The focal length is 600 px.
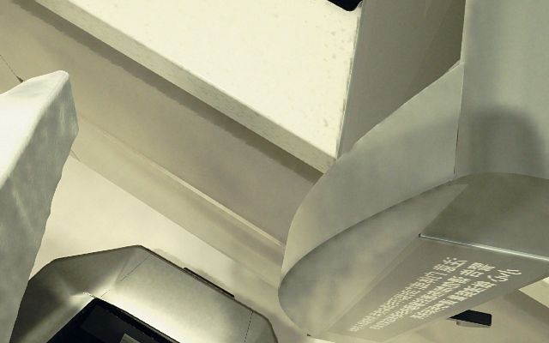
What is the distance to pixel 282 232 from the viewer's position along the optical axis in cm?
72.5

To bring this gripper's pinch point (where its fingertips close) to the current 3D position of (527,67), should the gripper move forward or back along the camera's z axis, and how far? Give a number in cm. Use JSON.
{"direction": "back", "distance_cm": 3.2}

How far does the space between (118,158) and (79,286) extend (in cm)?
20.0

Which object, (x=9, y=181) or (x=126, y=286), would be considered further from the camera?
(x=126, y=286)

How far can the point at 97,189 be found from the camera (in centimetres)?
123.7

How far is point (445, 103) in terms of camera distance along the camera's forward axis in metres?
0.10

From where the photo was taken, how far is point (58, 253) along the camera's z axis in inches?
46.75

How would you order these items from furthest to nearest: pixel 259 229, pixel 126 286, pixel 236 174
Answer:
pixel 126 286
pixel 259 229
pixel 236 174

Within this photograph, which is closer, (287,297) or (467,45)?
(467,45)

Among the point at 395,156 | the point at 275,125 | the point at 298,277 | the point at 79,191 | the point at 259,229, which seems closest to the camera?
the point at 395,156

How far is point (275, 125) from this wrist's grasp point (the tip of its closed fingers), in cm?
28.7

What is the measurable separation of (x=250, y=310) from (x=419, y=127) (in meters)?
0.82

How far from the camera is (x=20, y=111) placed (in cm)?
10.0

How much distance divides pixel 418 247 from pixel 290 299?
10.2 centimetres

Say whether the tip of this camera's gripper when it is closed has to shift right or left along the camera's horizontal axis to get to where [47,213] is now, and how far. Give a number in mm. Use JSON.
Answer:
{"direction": "left", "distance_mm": 53}

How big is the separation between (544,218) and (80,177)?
4.044 ft

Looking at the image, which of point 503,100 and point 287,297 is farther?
point 287,297

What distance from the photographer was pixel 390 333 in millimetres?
248

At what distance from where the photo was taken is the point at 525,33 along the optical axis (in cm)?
9.0

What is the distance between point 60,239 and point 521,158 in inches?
47.80

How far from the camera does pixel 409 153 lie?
0.338ft

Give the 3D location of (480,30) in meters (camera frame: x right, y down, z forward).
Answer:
(0.032, -0.022, 0.094)

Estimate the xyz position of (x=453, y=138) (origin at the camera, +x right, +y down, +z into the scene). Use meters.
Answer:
(0.027, -0.005, 0.091)

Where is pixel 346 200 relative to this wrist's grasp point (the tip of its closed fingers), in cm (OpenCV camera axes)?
(0.3, 1.6, 0.6)

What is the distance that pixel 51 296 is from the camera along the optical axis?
88.9 cm

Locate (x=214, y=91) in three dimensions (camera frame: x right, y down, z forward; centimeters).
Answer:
(-4.2, -5.6, 41.7)

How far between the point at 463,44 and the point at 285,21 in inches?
13.52
